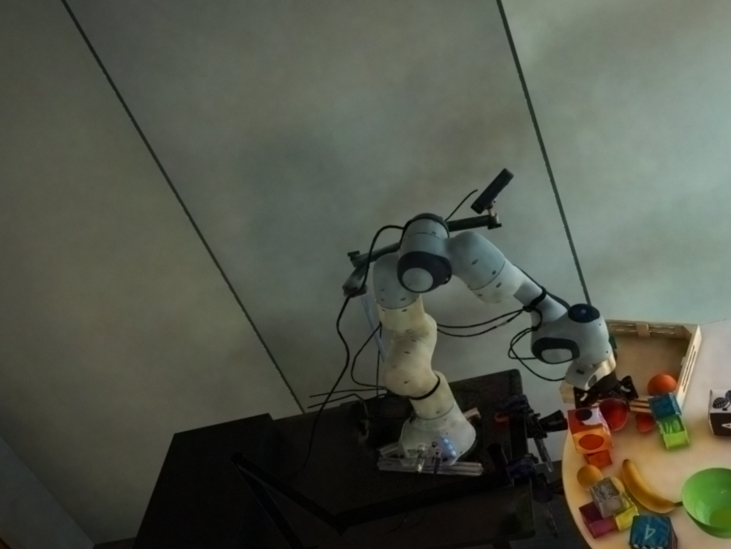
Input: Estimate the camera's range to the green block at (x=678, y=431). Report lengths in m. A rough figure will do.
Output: 2.0 m
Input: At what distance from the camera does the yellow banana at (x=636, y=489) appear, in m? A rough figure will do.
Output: 1.9 m
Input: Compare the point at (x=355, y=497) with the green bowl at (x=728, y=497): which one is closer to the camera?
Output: the green bowl at (x=728, y=497)
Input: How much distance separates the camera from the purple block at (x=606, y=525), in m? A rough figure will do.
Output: 1.9 m
